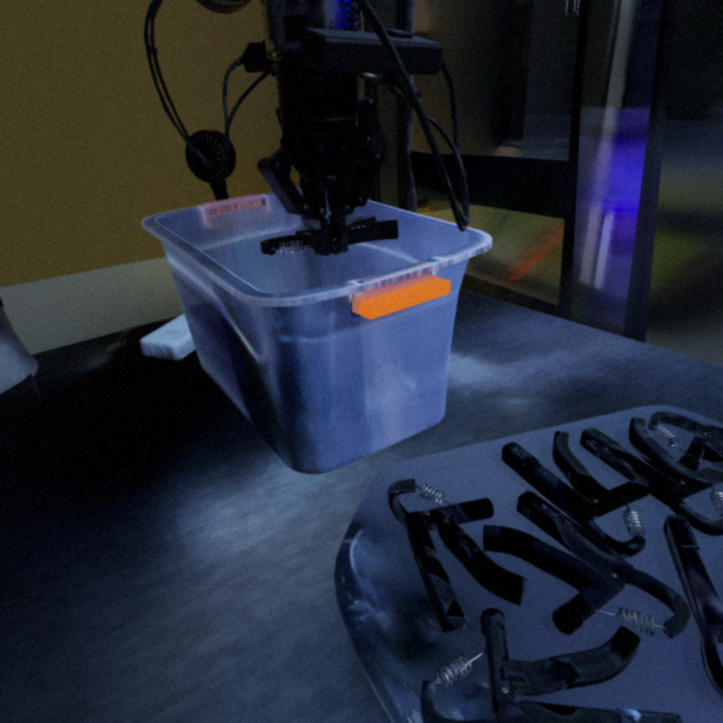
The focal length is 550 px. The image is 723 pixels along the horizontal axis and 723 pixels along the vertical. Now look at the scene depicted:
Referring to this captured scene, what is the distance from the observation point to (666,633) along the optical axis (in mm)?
386

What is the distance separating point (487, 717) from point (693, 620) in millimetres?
178

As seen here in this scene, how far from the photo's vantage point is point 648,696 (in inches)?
13.93

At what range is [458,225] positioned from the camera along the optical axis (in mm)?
468

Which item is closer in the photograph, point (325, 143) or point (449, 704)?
point (449, 704)

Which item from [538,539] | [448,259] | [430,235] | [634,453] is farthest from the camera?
[430,235]

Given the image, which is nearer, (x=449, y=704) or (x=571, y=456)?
(x=449, y=704)

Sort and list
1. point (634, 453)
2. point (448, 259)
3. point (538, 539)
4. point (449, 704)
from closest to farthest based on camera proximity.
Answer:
1. point (449, 704)
2. point (538, 539)
3. point (448, 259)
4. point (634, 453)

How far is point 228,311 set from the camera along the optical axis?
540 mm

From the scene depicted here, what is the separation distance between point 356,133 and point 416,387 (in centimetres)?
26.3

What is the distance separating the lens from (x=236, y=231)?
2.545 feet

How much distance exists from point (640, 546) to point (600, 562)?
43 mm

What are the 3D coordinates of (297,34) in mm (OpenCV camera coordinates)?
(-53, -269, 455)

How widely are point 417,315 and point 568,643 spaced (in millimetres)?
300

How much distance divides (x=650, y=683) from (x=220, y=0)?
827 millimetres

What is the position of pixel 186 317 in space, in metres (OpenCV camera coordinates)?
(-0.228, -0.057, 0.722)

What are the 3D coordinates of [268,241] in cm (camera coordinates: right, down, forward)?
(-10.0, -13.0, 59.8)

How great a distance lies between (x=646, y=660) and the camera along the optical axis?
37.4cm

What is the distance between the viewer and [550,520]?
46.6 centimetres

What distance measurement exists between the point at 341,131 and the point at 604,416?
1.351 feet

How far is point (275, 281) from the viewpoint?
0.829 meters

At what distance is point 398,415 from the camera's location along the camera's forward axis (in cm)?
58.9

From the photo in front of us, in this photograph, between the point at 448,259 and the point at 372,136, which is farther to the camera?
the point at 372,136
